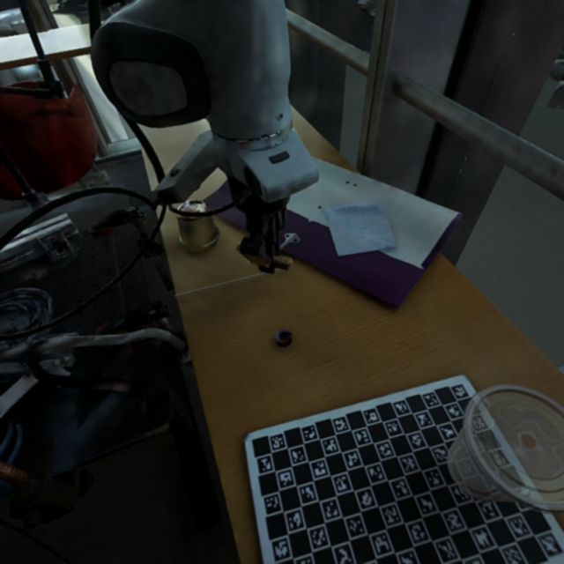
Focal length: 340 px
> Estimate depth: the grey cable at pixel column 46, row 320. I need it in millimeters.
I'd estimate 510 mm.
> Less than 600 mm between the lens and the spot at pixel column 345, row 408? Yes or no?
Yes
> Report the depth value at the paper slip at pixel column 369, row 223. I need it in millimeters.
It's roughly 654 mm from the lens.
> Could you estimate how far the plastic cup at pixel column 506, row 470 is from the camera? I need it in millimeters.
Somewhere near 275 mm.
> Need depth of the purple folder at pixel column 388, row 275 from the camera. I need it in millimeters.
It's 564 mm away.
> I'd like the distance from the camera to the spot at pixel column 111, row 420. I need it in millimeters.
Maybe 441 mm.
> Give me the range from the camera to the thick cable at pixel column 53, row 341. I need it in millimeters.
About 444 mm.
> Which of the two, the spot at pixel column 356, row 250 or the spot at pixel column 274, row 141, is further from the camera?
The spot at pixel column 356, row 250 is more distant.
